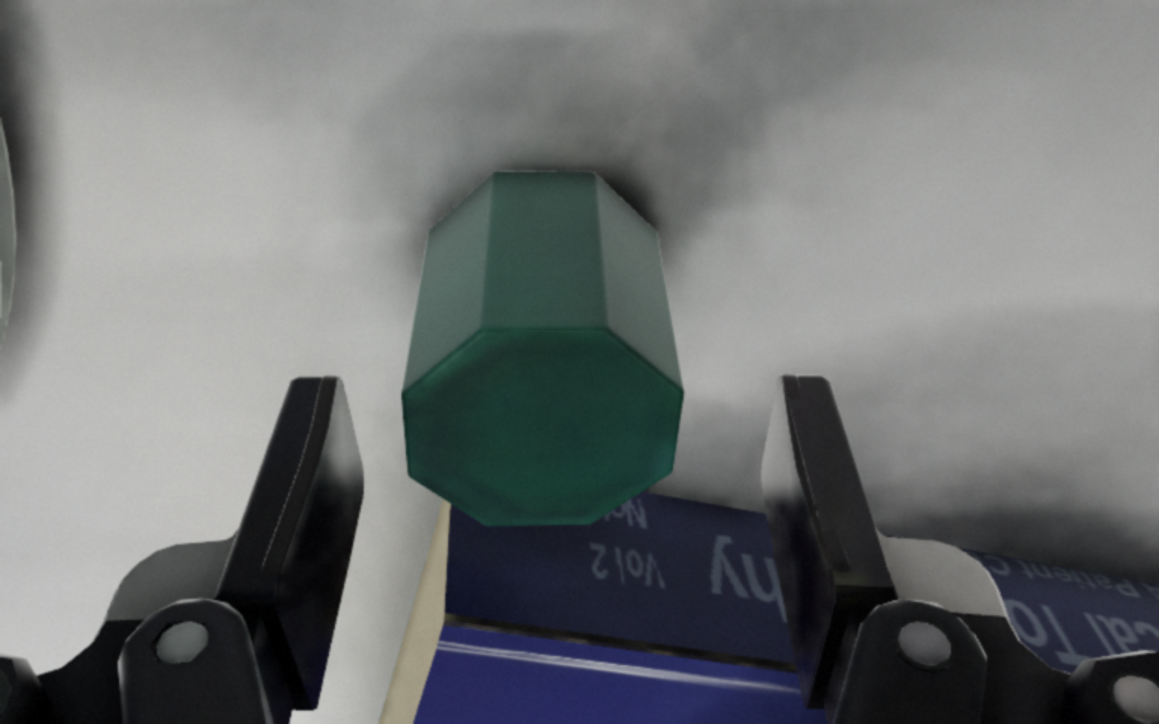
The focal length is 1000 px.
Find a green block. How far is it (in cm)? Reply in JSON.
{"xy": [596, 394], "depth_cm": 13.2}
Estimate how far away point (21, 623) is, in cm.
22.6
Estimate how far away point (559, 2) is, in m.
0.139
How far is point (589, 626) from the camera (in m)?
0.167
